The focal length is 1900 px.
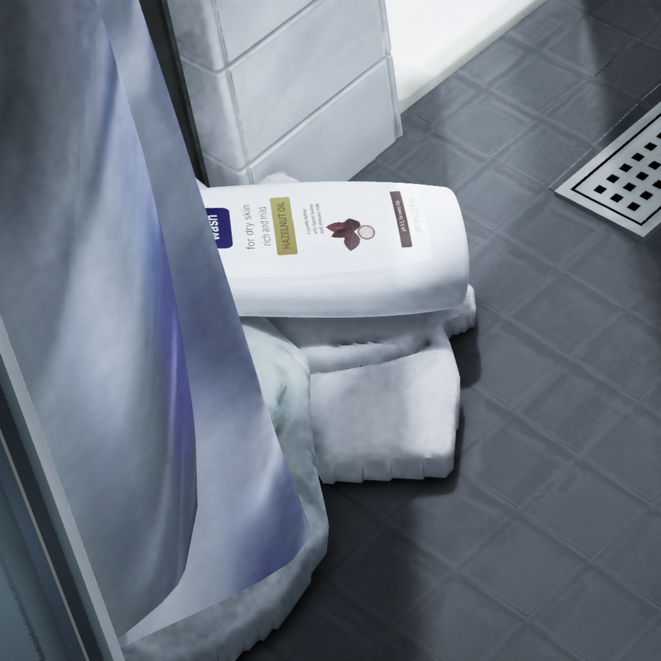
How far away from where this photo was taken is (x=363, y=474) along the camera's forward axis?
3.432ft

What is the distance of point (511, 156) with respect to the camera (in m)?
1.219

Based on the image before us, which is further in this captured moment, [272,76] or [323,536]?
[272,76]

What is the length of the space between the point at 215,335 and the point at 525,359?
0.569 metres

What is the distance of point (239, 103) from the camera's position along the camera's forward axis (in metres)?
1.108

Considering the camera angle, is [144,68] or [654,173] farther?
[654,173]

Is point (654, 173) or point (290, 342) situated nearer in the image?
point (290, 342)

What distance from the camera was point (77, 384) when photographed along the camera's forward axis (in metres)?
0.407

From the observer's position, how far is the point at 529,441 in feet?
3.473

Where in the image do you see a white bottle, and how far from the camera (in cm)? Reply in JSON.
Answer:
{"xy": [301, 246], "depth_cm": 105.8}

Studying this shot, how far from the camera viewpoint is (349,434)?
1.037 meters

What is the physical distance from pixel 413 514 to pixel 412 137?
310mm

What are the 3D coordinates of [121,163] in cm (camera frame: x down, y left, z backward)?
(-3.6, 4.5, -40.6)

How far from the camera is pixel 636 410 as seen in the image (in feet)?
3.495

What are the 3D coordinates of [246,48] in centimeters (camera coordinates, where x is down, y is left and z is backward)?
(-16.2, 4.9, -109.2)

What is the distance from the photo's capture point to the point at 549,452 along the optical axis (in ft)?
3.451

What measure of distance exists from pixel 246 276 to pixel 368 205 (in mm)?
92

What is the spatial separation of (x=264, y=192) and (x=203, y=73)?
0.255 feet
